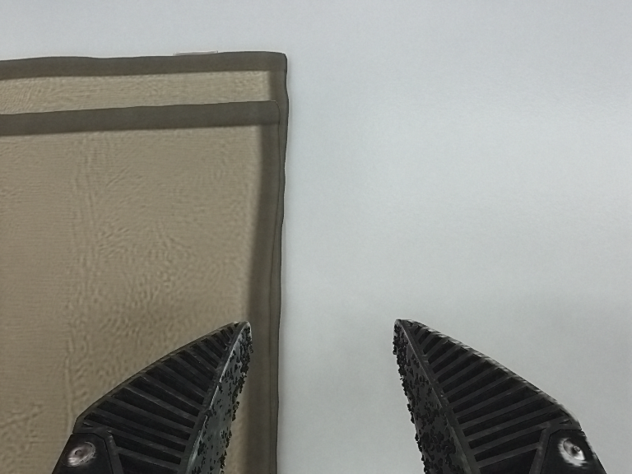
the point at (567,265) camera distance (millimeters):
233
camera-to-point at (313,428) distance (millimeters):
203
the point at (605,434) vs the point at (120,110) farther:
point at (120,110)
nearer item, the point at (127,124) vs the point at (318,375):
point at (318,375)
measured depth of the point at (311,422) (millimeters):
204
